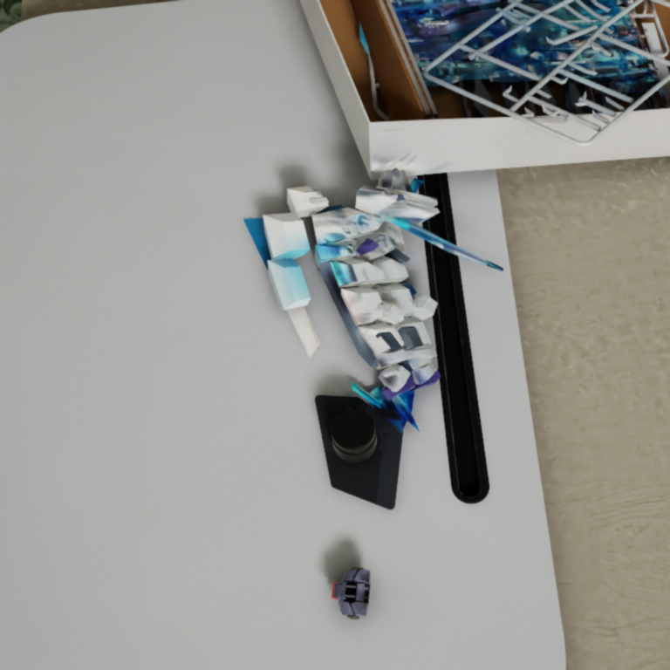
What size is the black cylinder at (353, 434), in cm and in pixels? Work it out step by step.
True span ≈ 2.9 cm
Opposite edges: (331, 437), (375, 432)
Span in the image = √((375 − 331)² + (437 − 432)²) = 44 px
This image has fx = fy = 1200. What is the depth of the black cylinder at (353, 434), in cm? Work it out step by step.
Depth = focal length × true span ÷ span in the image = 1200 × 2.9 ÷ 44 = 79.1 cm
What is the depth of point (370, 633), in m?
0.766
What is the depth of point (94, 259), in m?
0.879
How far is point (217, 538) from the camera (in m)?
0.795
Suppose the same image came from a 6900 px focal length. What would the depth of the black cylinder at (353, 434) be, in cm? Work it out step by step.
Depth = focal length × true span ÷ span in the image = 6900 × 2.9 ÷ 44 = 454.8 cm
